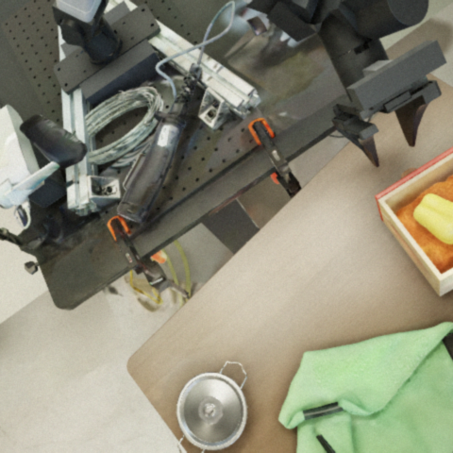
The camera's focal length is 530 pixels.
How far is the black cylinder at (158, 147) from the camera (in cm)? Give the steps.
Actual span: about 26.3 cm
Edges: (127, 218), (196, 64)
Span in pixels = sqrt((196 - 127)^2 + (218 - 64)^2) = 169 px
Distance = focal length * actual span / span in pixels = 530 * 26.3 / 169 = 82.5 cm
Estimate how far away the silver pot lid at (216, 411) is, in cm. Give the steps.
Actual span: about 9.8 cm
Edges: (176, 411), (247, 411)
Span in pixels = 247 - 176 = 71 px
Distance = focal length * actual span / span in pixels = 530 * 9.8 / 71 = 73.2 cm
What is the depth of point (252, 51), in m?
0.878
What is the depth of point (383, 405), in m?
0.654
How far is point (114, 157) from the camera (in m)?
0.884
